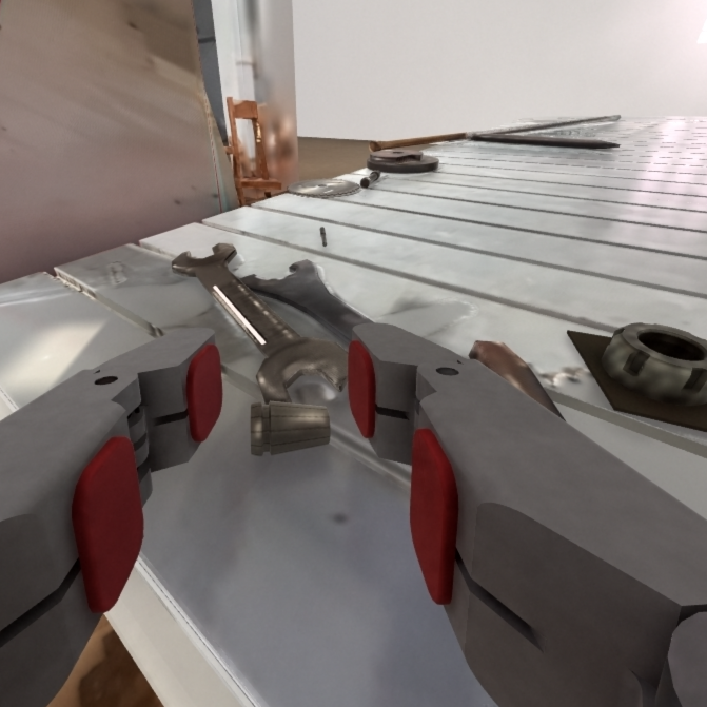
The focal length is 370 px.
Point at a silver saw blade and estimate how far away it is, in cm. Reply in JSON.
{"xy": [298, 188], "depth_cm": 59.1}
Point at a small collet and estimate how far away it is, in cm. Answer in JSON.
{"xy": [272, 435], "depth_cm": 15.0}
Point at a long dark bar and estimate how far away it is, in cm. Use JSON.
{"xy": [485, 138], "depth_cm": 101.6}
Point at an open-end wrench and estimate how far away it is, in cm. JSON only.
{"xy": [237, 303], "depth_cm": 26.1}
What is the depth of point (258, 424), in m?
0.150
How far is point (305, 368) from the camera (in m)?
0.198
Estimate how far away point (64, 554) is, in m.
0.063
